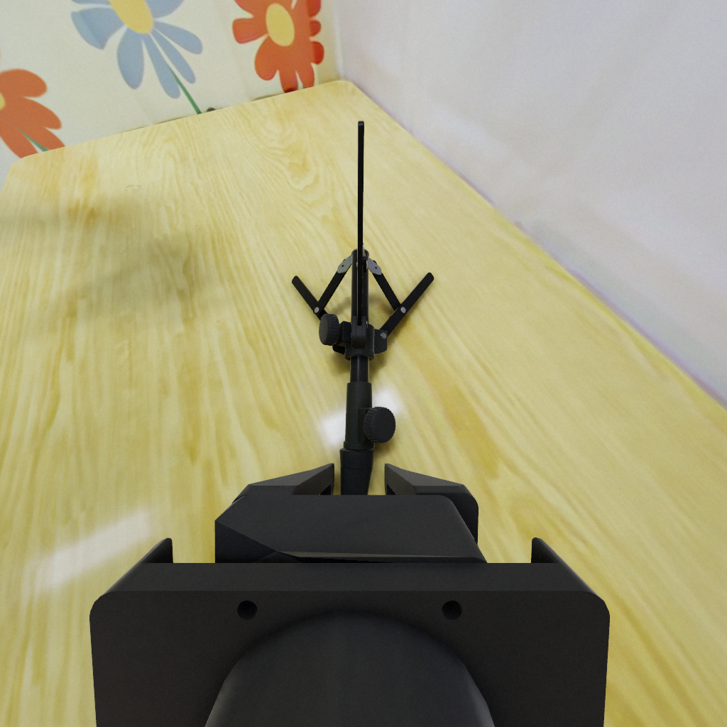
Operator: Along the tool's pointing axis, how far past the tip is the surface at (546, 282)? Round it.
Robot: 4 inches.
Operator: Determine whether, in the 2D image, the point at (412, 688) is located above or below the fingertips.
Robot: Below.
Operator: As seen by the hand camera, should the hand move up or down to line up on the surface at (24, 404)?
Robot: Up.
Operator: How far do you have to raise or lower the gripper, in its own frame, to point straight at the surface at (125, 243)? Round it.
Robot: 8 inches up.
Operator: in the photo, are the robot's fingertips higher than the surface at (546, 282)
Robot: No.
